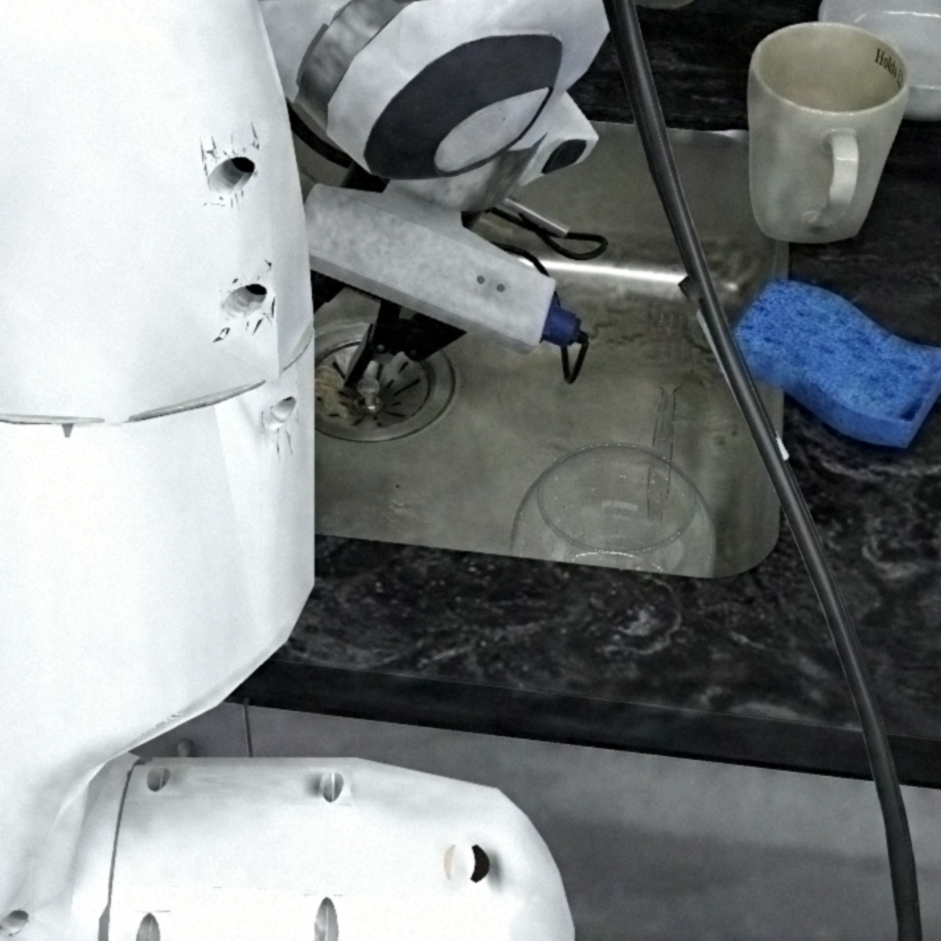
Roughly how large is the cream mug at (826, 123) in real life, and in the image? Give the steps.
True size ≈ 13.2 cm
Edges: (817, 242), (834, 22)
Size in the image = √((834 − 817)² + (242 − 22)²) = 221 px
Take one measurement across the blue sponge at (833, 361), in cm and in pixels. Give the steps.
True size ≈ 11.9 cm
Edges: (741, 319), (931, 406)
Size in the image = √((931 − 741)² + (406 − 319)²) = 209 px
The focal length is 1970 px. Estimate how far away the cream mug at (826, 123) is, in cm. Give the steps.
Distance = focal length × true size / size in the image = 1970 × 13.2 / 221 = 117.7 cm
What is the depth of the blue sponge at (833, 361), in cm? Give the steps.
Distance = focal length × true size / size in the image = 1970 × 11.9 / 209 = 112.2 cm
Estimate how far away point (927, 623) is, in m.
1.012
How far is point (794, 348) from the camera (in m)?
1.116
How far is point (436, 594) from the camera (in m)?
1.025
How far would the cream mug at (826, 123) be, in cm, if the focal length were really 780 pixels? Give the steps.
Distance = focal length × true size / size in the image = 780 × 13.2 / 221 = 46.6 cm
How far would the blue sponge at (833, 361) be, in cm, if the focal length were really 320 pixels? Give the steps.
Distance = focal length × true size / size in the image = 320 × 11.9 / 209 = 18.2 cm
